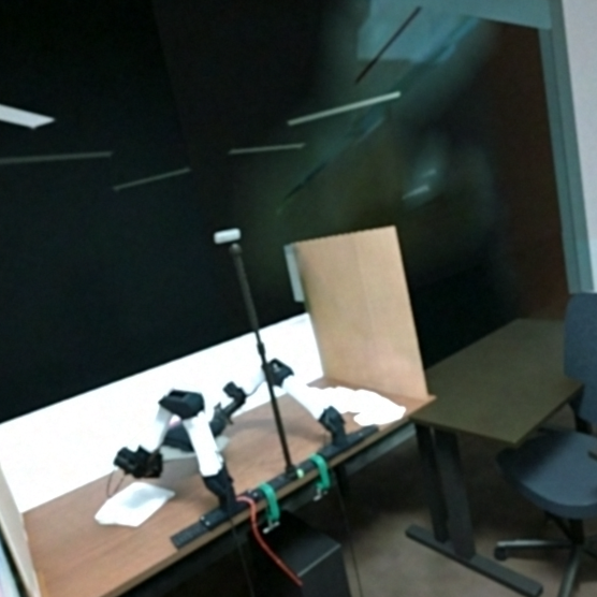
<question>What's the straight distance from the white crumpled clothing at pixel x=380, y=413 over to the white folded cloth at pixel x=126, y=507 (meters)? Leave out the unit.</question>
<answer>1.06</answer>
<question>What's the straight distance from the spot at x=550, y=341 over to the spot at x=98, y=467 (meters)? Leave out the unit.</question>
<answer>2.37</answer>
<question>What's the straight distance from the spot at x=321, y=469 over to the spot at x=395, y=255 (meters)? Leave out the unit.</question>
<answer>0.94</answer>
<question>What's the straight distance from the spot at x=317, y=309 over to the spot at x=274, y=476 (meters)? Leave out the unit.</question>
<answer>1.09</answer>
<question>How far into the scene is the white crumpled clothing at pixel x=380, y=413, counting from the camera (meters)? Leave out the unit.</question>
<answer>2.00</answer>
<question>Say whether the white folded cloth at pixel x=126, y=507 sits closer to the lens than the spot at x=550, y=341 does.</question>
<answer>Yes.</answer>
<question>The spot at x=317, y=309 vs the spot at x=192, y=397: how much deeper into the scene is the first (meters)? Leave out the unit.</question>
<answer>1.12</answer>
<question>Let me know the depth of the spot at x=98, y=467. (in meters) Leave out the unit.</question>
<answer>2.04</answer>
